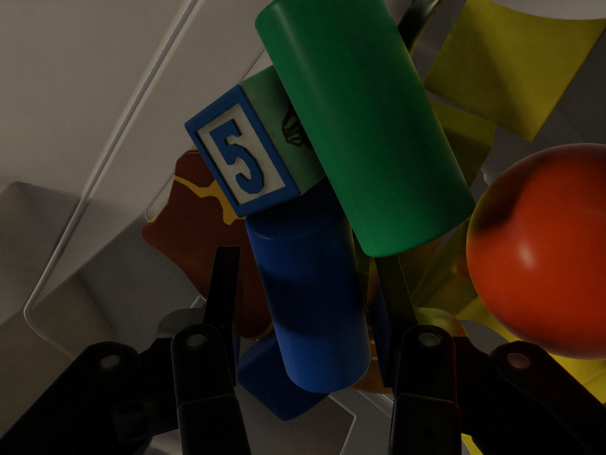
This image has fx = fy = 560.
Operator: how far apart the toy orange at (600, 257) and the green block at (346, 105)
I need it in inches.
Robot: ~2.4 inches
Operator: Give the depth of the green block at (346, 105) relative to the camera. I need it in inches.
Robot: ~4.6 inches
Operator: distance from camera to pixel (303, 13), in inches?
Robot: ~4.5 inches
